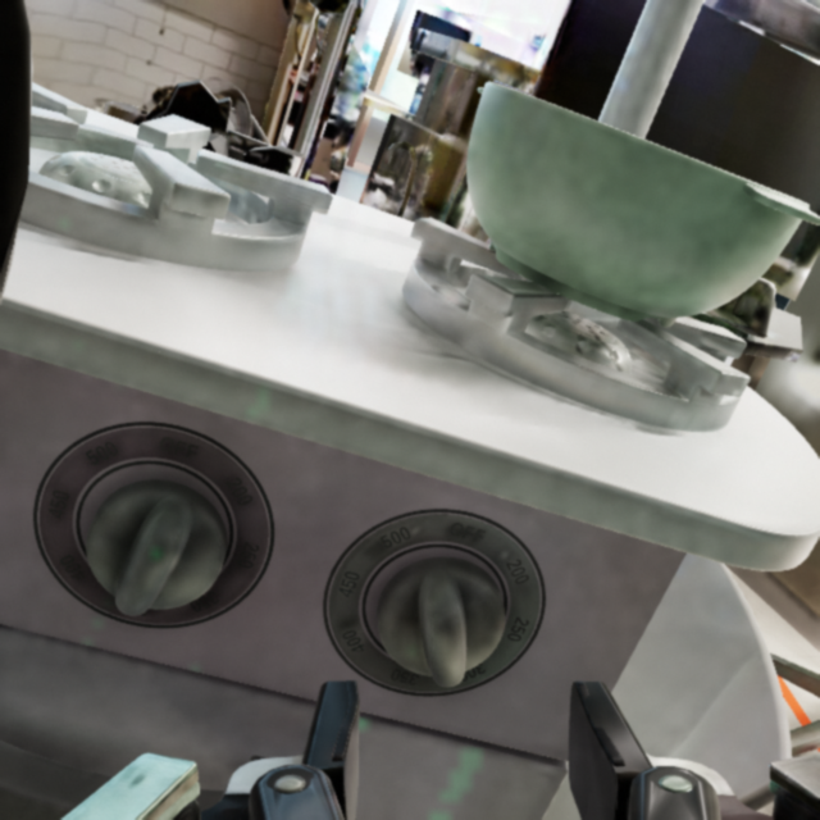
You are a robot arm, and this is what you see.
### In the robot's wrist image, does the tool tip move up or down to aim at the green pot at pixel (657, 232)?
In the picture, up.

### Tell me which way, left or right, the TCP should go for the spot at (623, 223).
Right, that's it.

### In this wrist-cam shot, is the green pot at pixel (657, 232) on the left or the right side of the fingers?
Right, judging by the image.

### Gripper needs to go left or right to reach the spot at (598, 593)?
Right!

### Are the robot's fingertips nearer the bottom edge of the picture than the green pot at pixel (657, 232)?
Yes.

